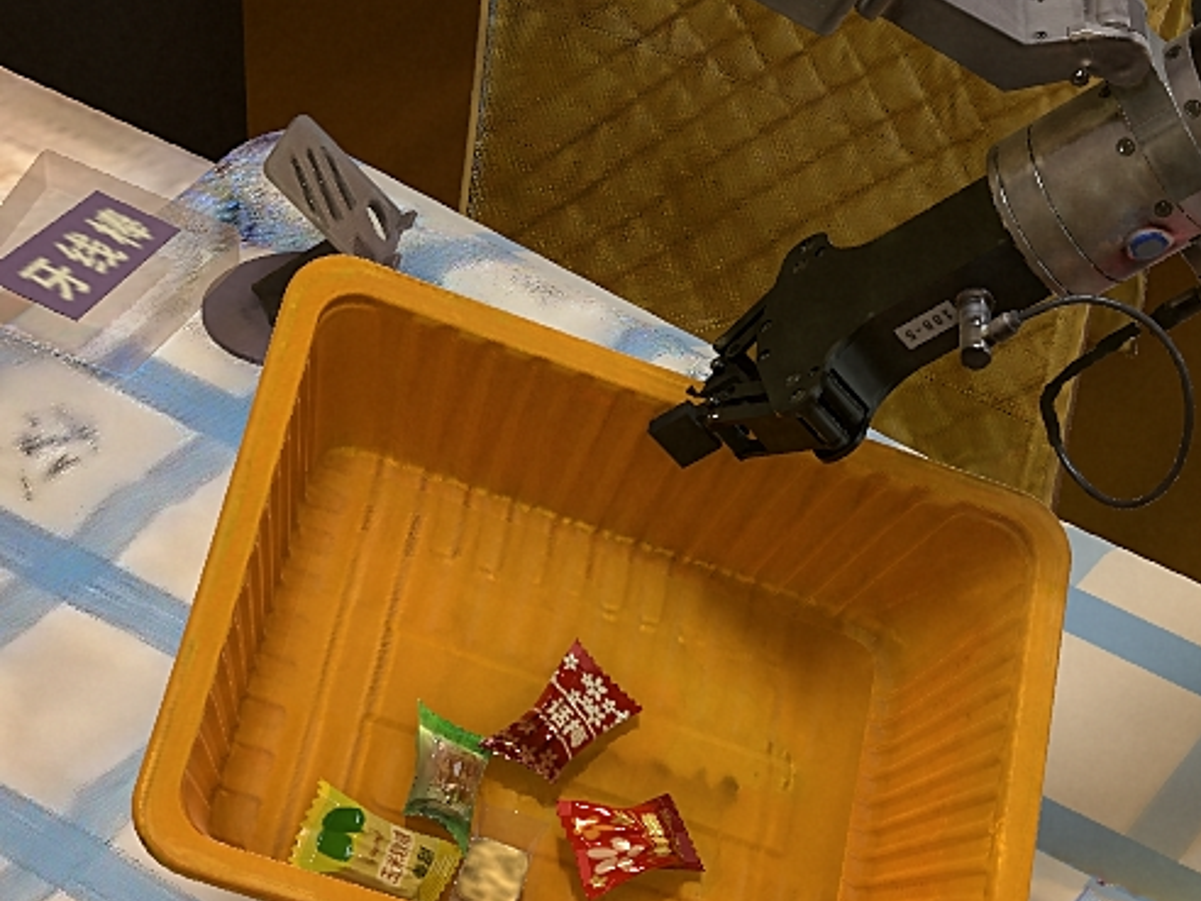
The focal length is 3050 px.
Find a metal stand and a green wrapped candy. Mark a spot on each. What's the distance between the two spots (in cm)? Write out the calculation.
Metal stand: at (225, 321), depth ≈ 139.6 cm
Green wrapped candy: at (438, 785), depth ≈ 95.2 cm
Gap across the image ≈ 22.4 cm
Depth gap = 139.6 - 95.2 = 44.4 cm
Distance = √(gap across the image² + depth gap²) = √(22.4² + 44.4²) = 49.7 cm
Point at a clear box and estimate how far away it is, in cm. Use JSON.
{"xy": [91, 277], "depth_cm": 138.2}
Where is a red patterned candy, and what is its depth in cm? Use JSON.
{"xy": [591, 701], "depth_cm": 99.3}
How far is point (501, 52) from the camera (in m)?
1.864
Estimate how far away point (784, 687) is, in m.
1.038
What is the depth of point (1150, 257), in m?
0.925
